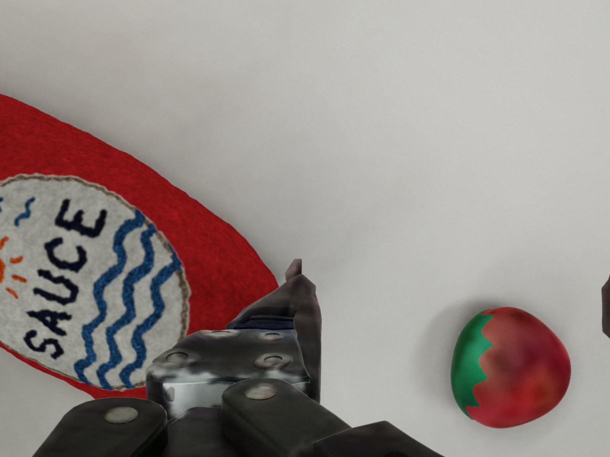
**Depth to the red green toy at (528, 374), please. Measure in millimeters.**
It's about 273 millimeters away.

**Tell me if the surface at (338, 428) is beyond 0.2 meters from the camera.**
No.

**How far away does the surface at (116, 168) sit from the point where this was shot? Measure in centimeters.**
About 24.4 centimeters from the camera.

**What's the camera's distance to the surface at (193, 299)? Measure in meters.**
I'd say 0.231 meters.

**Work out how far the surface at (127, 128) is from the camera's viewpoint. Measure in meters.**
Around 0.292 meters.

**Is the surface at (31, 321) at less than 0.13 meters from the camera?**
No.

